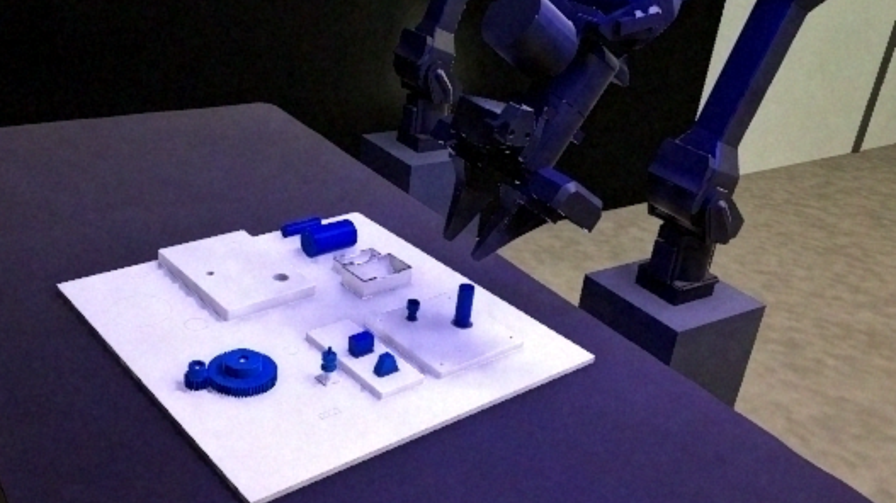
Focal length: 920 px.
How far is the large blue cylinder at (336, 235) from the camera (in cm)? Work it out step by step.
Real size ≈ 6.5 cm
Endpoints: (301, 245), (356, 231)
Size in the image = √((356 - 301)² + (245 - 231)²) = 57 px
Depth = focal length × real size / size in the image = 920 × 6.5 / 57 = 104.9 cm
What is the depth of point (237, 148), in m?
1.339
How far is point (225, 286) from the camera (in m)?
0.932
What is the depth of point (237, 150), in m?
1.332
